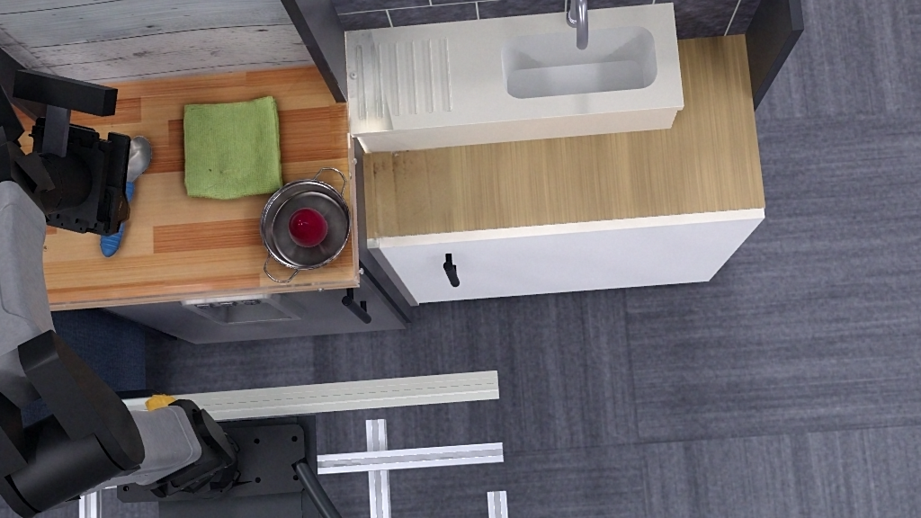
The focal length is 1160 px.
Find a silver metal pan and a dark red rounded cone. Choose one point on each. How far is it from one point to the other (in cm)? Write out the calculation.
Silver metal pan: pixel (276, 230), depth ~ 126.6 cm
Dark red rounded cone: pixel (302, 230), depth ~ 122.3 cm
Gap across the image ~ 3.4 cm
Depth gap = 126.6 - 122.3 = 4.3 cm
Straight-line distance = sqrt(gap across the image**2 + depth gap**2) = sqrt(3.4**2 + 4.3**2) = 5.5 cm
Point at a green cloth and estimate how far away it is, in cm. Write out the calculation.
Pixel: (243, 156)
Opposite edges: (228, 103), (234, 198)
Span in the image = sqrt((234 - 228)**2 + (198 - 103)**2) = 95 px
True span ~ 11.0 cm
Distance = focal length * true span / span in the image = 1160 * 11.0 / 95 = 134.3 cm
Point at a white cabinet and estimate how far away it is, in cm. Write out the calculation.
Pixel: (464, 272)
Opposite edges: (395, 271), (740, 244)
Span in the image = sqrt((740 - 395)**2 + (271 - 244)**2) = 346 px
True span ~ 45.4 cm
Distance = focal length * true span / span in the image = 1160 * 45.4 / 346 = 152.2 cm
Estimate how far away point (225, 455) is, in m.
1.123
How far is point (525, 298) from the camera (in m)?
1.842
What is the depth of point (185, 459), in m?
1.045
